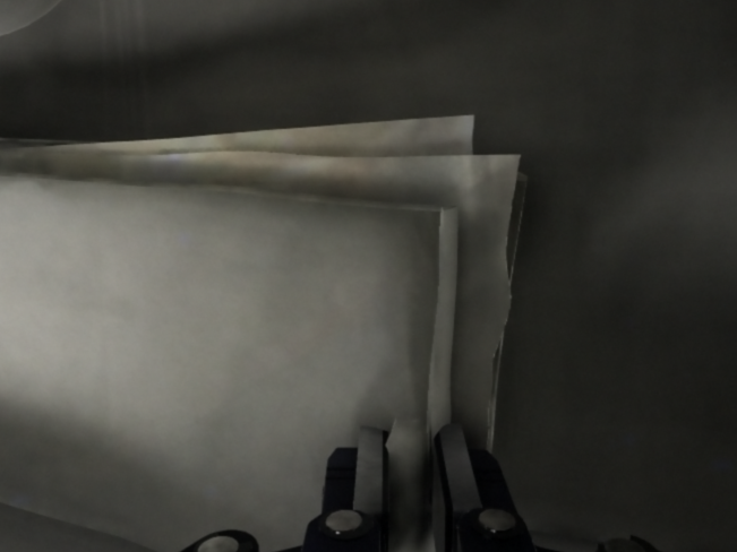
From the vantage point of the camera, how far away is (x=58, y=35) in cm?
23.2

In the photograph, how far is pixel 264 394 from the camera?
0.16 metres

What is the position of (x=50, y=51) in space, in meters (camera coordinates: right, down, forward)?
(-0.112, -0.079, 0.235)

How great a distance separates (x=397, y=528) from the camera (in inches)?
5.20

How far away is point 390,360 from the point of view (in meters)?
0.14

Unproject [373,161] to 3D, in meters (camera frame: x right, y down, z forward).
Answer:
(0.001, -0.025, 0.145)

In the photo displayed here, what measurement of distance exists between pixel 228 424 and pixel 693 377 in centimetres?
13.5

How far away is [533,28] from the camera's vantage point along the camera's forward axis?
186 millimetres

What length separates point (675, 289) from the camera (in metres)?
0.19

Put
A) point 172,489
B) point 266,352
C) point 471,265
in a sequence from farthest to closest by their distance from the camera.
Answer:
point 172,489
point 266,352
point 471,265

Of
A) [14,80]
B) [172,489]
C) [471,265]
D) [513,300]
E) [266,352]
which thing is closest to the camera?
[471,265]

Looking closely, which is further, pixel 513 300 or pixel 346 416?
pixel 513 300

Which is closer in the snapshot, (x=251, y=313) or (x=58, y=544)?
(x=251, y=313)

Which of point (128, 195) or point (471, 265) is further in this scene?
point (128, 195)

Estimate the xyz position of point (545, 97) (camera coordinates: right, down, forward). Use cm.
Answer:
(5.1, -5.2, 19.0)

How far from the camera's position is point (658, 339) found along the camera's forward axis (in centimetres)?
19.7

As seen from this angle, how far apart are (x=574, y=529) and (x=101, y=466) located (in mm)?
150

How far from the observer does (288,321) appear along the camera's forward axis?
154mm

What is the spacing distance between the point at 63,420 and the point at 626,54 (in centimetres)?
19.2

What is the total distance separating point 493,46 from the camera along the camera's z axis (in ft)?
0.63

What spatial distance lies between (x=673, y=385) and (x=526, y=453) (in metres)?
0.05

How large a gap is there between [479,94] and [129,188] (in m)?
0.10

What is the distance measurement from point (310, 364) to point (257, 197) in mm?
40
